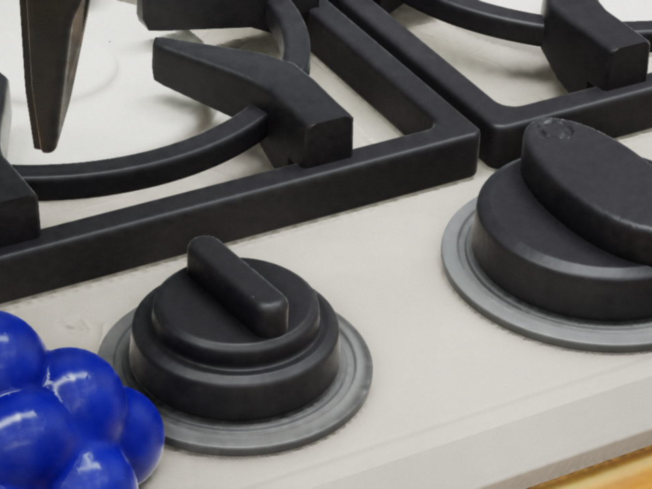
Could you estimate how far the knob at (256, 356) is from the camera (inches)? 15.8 inches
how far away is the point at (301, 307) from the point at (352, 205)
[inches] 2.5 inches
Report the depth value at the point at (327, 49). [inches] 20.5 inches
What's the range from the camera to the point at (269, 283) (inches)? 16.0 inches
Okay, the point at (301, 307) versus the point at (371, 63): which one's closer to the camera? the point at (301, 307)
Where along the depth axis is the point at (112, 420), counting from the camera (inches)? 14.9 inches
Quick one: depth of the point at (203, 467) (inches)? 15.7 inches
